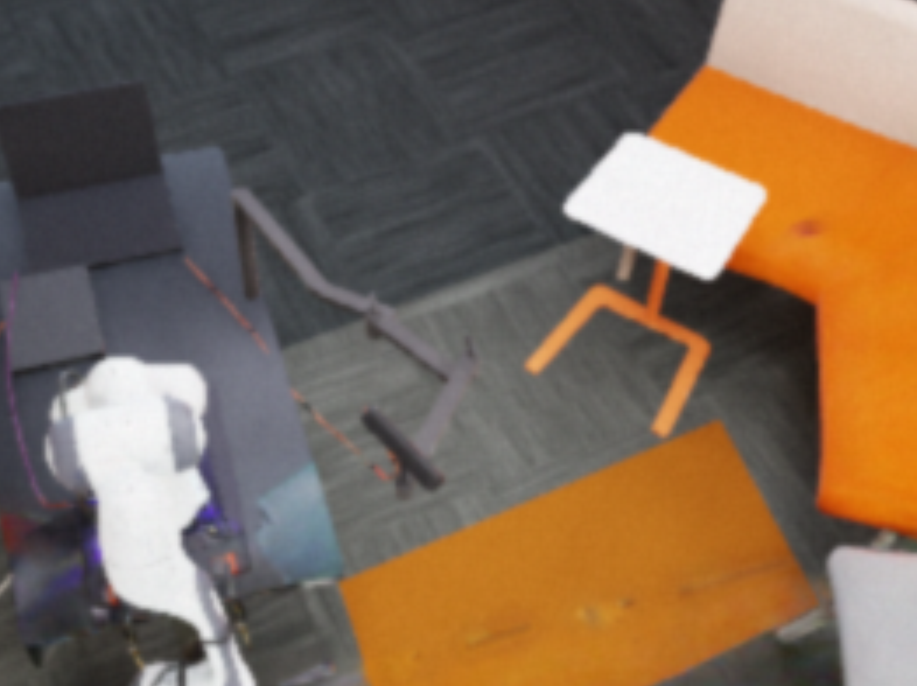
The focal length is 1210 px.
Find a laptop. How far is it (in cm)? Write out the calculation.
Pixel: (85, 201)
Endpoints: (66, 91), (106, 265)
Size in pixels = sqrt((106 - 66)^2 + (265 - 91)^2) = 179 px
Real size ≈ 38.6 cm
Depth = focal length * real size / size in pixels = 1210 * 38.6 / 179 = 260.9 cm
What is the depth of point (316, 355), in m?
3.584
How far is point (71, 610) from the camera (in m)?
2.279
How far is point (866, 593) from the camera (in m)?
2.693
